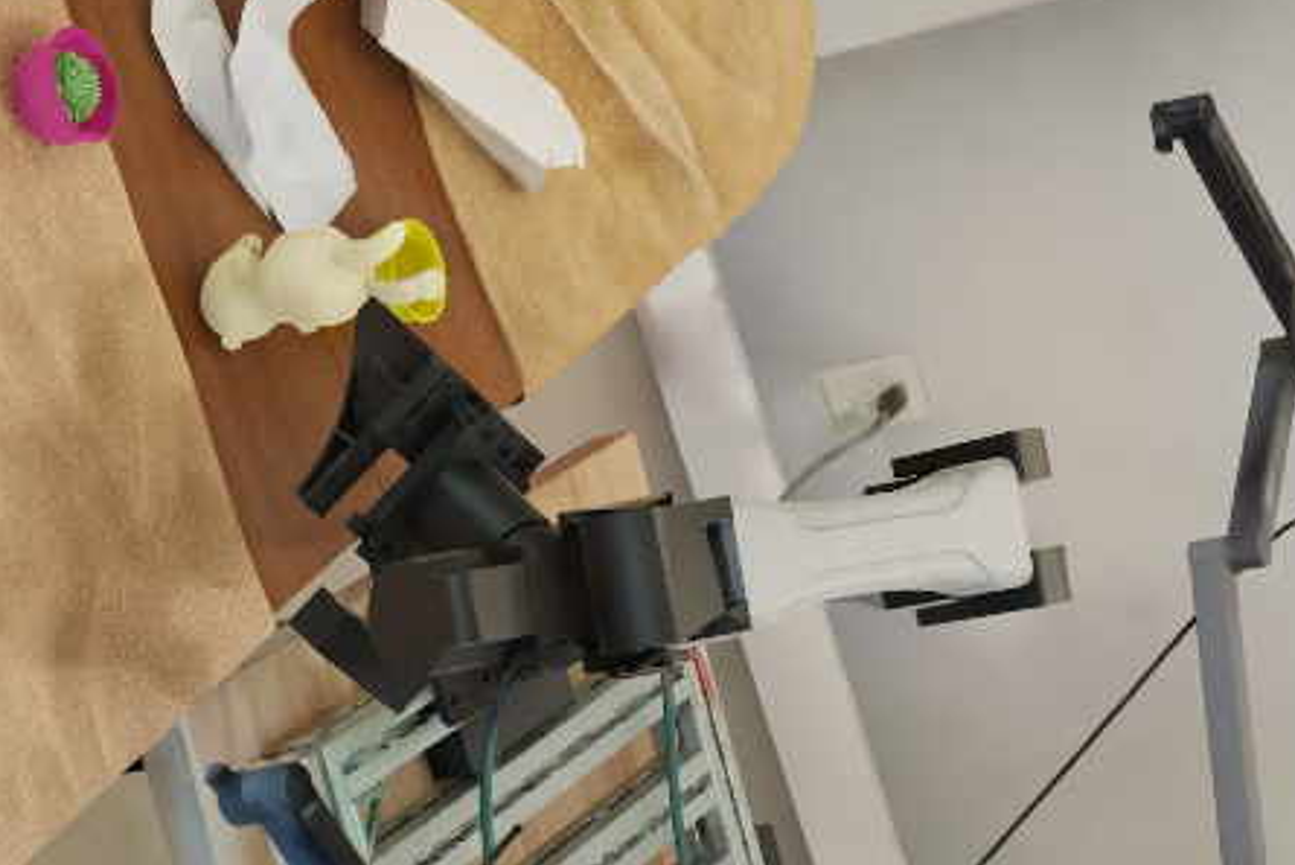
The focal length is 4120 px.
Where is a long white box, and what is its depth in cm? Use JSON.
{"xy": [391, 10], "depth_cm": 235.6}
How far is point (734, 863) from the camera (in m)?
2.67
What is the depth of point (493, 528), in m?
2.04
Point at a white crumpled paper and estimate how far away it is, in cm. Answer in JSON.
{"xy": [248, 117], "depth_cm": 225.8}
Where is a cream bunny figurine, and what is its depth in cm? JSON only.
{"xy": [312, 275], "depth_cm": 215.8}
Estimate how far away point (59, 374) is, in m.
2.08
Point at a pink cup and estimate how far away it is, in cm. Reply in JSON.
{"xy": [33, 94], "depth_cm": 206.3}
